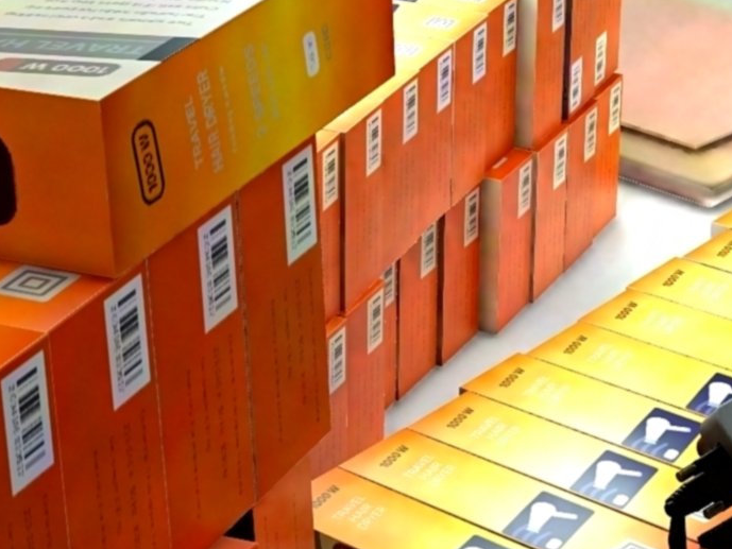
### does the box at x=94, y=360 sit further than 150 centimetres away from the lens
No

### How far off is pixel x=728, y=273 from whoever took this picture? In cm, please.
Approx. 151 centimetres

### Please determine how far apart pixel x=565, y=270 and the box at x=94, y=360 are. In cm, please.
Approx. 108 centimetres

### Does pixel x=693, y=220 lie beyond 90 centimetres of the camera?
Yes

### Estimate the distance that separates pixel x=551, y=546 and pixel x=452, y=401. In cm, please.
Approx. 15 centimetres

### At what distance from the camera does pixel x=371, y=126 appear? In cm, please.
Approx. 144 centimetres

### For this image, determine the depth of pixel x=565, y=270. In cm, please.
Approx. 177 centimetres

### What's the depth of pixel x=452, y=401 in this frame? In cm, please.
Approx. 136 centimetres

